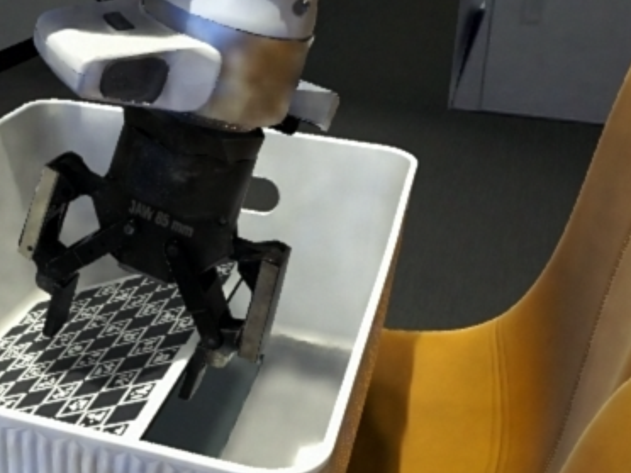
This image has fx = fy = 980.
1. From where this photo was taken, how far away is the surface at (x=431, y=455)? A rough figure will do.
roughly 0.65 metres
2. i need the depth for the surface at (x=268, y=27)
A rough figure will do.
roughly 0.45 metres
3. what depth is the surface at (x=163, y=22) at
A rough figure will do.
roughly 0.45 metres
